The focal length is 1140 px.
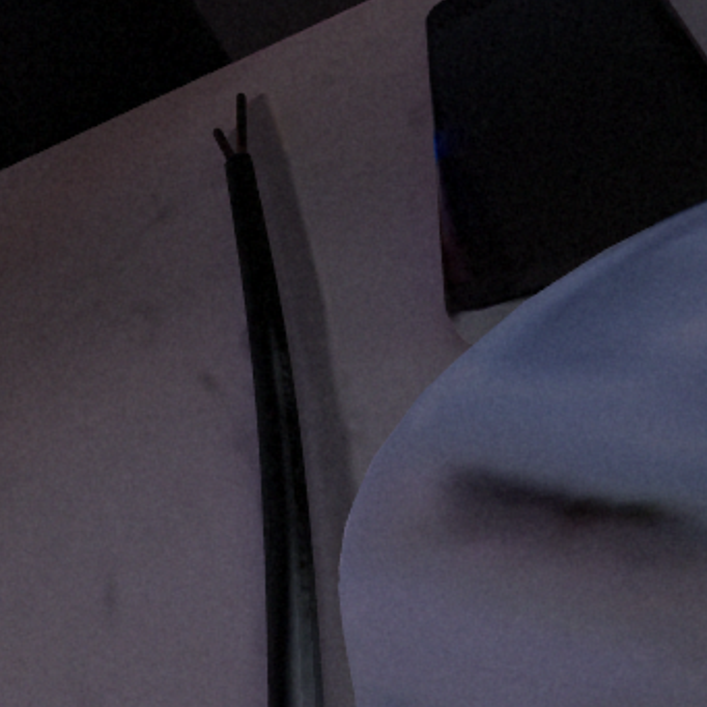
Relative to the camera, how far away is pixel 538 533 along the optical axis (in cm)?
20.4

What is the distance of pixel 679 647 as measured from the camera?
0.642 feet

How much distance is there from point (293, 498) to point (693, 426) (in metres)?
0.11

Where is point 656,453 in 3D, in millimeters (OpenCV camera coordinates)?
(49, 16, 182)

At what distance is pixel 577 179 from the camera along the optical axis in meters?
0.28

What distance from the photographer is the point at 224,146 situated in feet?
1.31

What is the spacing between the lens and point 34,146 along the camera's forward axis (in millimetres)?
545

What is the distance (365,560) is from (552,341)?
57mm

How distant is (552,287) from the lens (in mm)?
202

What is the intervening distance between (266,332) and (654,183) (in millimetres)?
109

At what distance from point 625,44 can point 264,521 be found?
165mm

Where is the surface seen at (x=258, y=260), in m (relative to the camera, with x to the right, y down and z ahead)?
(-0.028, -0.028, 0.333)

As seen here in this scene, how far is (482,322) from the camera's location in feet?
0.87

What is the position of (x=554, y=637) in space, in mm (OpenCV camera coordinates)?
(36, 50, 204)

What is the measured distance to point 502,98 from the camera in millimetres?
321

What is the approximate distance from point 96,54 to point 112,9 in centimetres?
2.3

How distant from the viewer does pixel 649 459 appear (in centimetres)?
18.3
